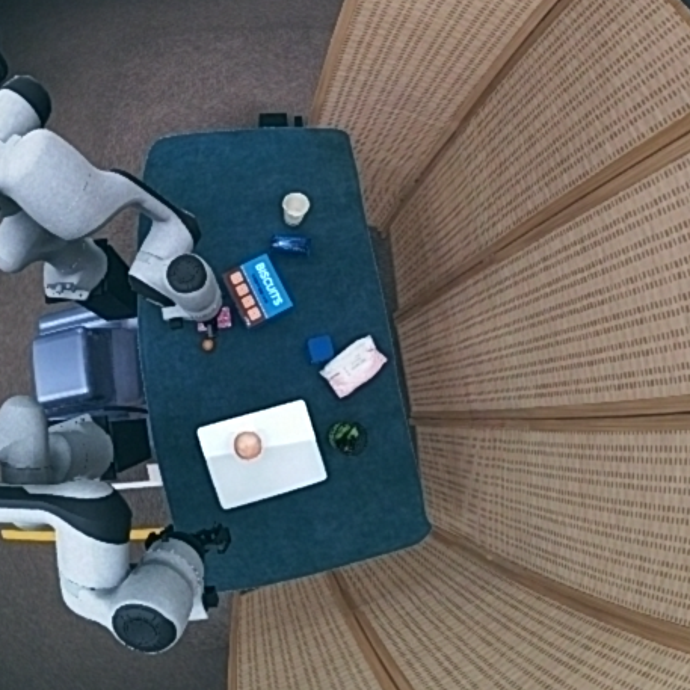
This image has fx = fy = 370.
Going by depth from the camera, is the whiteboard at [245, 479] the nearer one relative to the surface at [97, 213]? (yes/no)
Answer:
no
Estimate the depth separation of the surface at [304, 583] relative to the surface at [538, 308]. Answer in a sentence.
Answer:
It's 0.511 meters farther away.
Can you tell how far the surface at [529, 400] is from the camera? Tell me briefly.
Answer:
0.930 meters or so.
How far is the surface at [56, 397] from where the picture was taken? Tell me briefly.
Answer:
0.810 meters from the camera.
